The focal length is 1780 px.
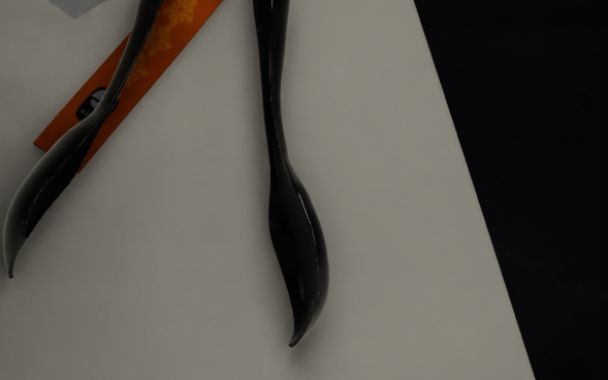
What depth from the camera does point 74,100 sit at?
85.7 centimetres

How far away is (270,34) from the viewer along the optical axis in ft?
2.870

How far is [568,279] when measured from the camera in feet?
5.953

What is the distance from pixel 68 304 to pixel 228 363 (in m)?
0.078

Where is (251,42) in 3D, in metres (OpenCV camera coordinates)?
(-0.027, -0.075, 0.907)

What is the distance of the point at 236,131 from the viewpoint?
2.879ft

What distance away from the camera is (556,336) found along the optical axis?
1.776 m

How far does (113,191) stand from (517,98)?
1126 mm

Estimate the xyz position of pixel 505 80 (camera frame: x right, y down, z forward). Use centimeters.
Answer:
(21.8, -11.9, 192.4)

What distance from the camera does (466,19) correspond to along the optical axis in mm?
1953

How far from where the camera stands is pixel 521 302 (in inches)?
70.27

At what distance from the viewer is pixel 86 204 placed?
83.3 centimetres

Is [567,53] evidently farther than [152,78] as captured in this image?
Yes

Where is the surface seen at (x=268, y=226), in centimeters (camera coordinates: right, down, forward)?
(-1.7, 1.8, 85.0)

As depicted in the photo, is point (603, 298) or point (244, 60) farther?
point (603, 298)

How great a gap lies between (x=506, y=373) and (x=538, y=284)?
0.961 metres

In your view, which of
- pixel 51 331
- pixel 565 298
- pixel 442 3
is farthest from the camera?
pixel 442 3

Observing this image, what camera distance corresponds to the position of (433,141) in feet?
2.977

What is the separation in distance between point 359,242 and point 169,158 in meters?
0.101

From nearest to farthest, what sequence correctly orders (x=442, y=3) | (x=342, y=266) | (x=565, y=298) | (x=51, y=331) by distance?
1. (x=51, y=331)
2. (x=342, y=266)
3. (x=565, y=298)
4. (x=442, y=3)

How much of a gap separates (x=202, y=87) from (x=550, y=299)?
3.190ft

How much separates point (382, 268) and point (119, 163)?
137 mm

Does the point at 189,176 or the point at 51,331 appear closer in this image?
the point at 51,331
